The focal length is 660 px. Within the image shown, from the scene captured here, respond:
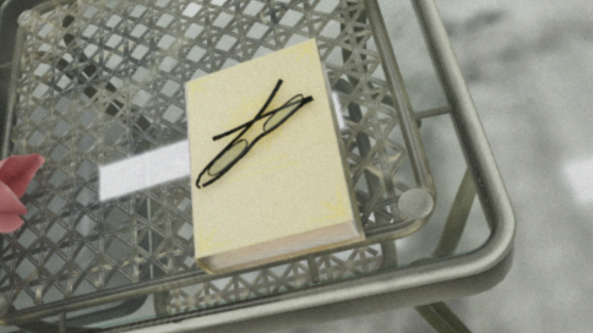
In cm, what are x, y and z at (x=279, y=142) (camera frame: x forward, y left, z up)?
(66.9, 1.8, 2.4)

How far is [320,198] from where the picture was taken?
623 mm

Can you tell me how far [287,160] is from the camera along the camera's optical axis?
0.655m

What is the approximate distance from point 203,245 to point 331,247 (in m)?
0.122

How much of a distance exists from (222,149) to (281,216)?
107mm

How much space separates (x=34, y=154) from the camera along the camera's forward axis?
80.5 cm

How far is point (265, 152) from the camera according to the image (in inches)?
26.31

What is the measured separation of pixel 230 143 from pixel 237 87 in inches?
3.06

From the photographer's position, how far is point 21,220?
77.4cm

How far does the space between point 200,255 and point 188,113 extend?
0.177m

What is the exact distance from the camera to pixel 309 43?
0.723 m

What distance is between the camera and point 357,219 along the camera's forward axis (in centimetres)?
65.4

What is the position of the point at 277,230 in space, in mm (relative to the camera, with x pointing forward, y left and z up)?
(620, 19, -60)

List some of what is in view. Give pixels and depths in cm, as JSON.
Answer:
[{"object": "black framed eyeglasses", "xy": [232, 158], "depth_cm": 65.8}, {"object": "pink cloth", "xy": [4, 189], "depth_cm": 74.3}, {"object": "pale yellow book", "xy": [243, 224], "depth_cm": 63.4}]

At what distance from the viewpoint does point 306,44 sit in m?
0.724
